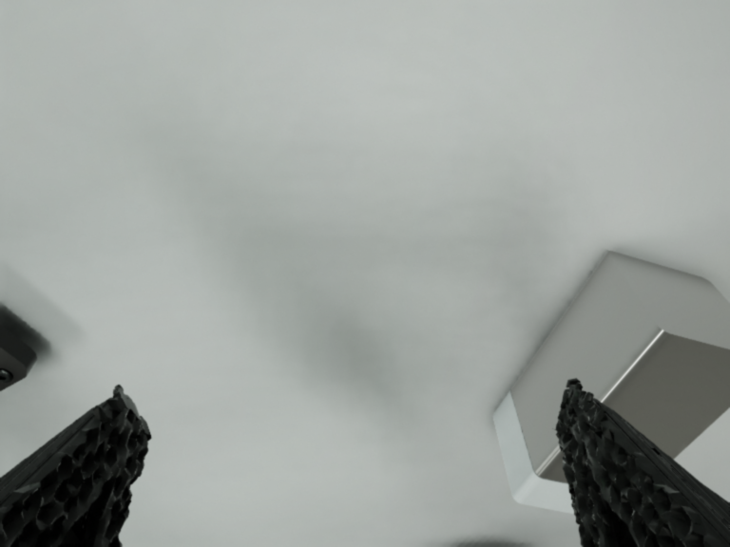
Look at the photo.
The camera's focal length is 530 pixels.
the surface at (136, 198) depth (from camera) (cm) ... 24
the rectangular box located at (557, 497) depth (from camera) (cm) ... 27
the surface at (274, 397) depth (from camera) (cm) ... 31
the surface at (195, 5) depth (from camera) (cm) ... 19
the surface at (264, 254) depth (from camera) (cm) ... 25
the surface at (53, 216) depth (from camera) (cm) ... 24
